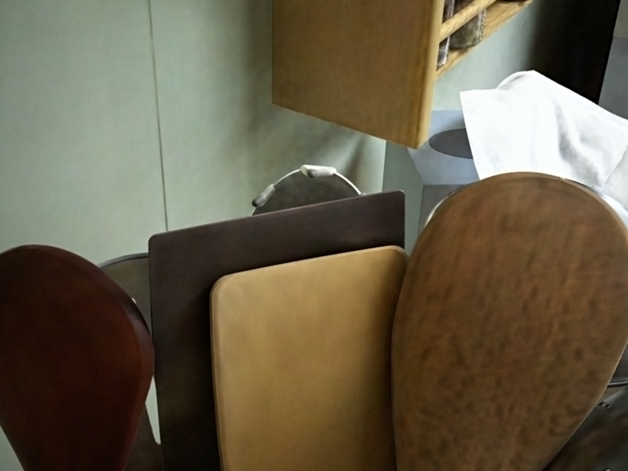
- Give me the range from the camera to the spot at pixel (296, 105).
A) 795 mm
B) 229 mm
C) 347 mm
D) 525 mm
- D
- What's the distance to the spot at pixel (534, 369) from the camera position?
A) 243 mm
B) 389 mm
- A
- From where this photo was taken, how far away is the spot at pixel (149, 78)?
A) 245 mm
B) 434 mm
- B
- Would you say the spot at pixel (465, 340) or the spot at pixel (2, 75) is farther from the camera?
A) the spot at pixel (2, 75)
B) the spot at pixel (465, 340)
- A
